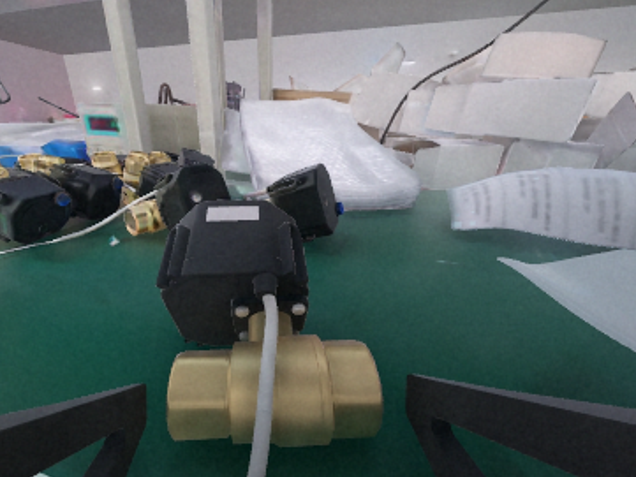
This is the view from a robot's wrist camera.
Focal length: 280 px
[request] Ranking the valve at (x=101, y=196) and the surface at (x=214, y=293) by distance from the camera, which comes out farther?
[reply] The valve at (x=101, y=196)
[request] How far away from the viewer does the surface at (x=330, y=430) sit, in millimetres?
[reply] About 87 millimetres
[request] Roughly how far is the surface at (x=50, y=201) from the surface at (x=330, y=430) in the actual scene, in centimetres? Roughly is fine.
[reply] About 31 centimetres
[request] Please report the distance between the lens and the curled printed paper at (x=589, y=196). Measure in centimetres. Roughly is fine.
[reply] About 29 centimetres
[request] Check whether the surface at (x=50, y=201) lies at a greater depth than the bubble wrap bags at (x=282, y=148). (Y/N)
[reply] N
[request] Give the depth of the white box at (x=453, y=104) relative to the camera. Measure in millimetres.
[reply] About 530 millimetres
